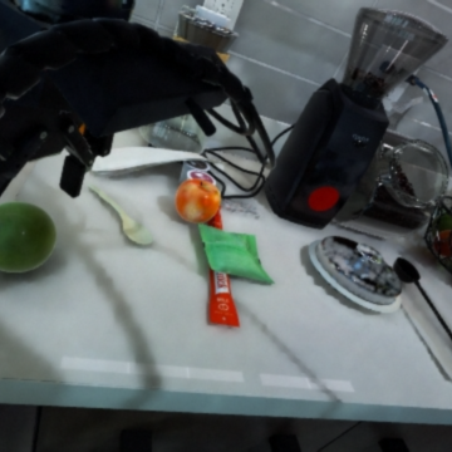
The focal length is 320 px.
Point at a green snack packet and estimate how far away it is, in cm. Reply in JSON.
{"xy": [227, 256], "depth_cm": 42.4}
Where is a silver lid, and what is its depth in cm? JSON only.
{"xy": [377, 278], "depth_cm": 46.9}
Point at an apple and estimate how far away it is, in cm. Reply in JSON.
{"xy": [196, 206], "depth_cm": 45.6}
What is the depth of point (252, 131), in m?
0.231
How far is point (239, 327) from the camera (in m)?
0.353
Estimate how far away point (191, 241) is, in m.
0.459
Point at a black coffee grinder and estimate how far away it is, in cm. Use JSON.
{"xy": [330, 142], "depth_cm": 51.4}
